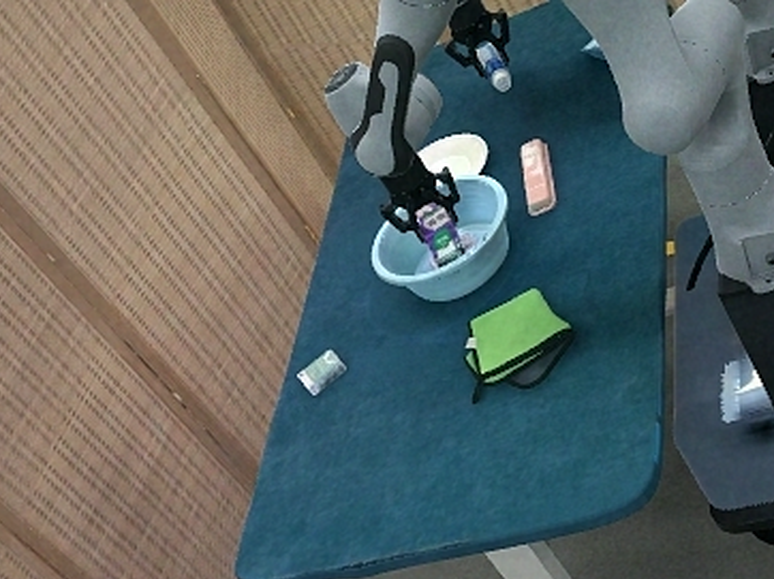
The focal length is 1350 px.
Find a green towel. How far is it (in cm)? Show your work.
Pixel: (537, 334)
Endpoints: (470, 370), (564, 321)
Apparent span = √((564 − 470)² + (370 − 321)²) = 106 px
Actual span ≈ 17.0 cm
Distance = focal length × actual span / apparent span = 1350 × 17.0 / 106 = 216.5 cm
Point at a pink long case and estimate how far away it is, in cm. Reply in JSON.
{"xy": [535, 159], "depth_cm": 241.3}
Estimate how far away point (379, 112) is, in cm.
196.1
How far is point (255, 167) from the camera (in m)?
3.037
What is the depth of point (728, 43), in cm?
177.3
